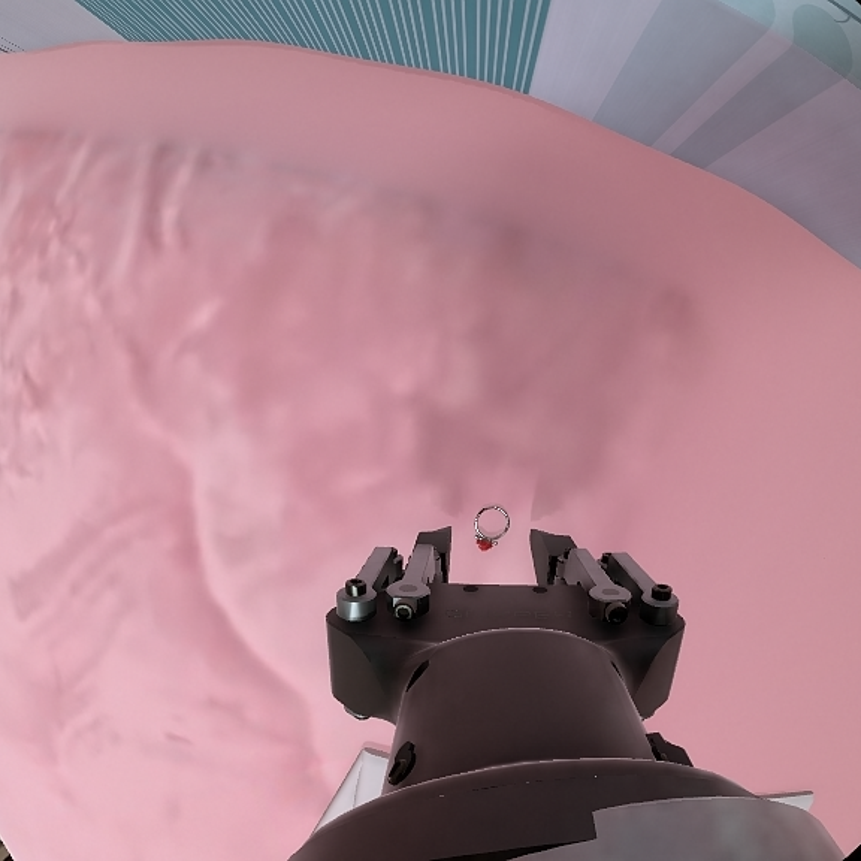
Prompt: How far left or right of the fingertips is pixel (414, 313)?
Response: 4 cm to the left.

Prompt: how far is pixel (199, 787) in front of gripper along the direction its pointing
Response: 4 cm.

Prompt: For pixel (577, 468), what's the left/right correction for the gripper?
Response: 4 cm to the right.

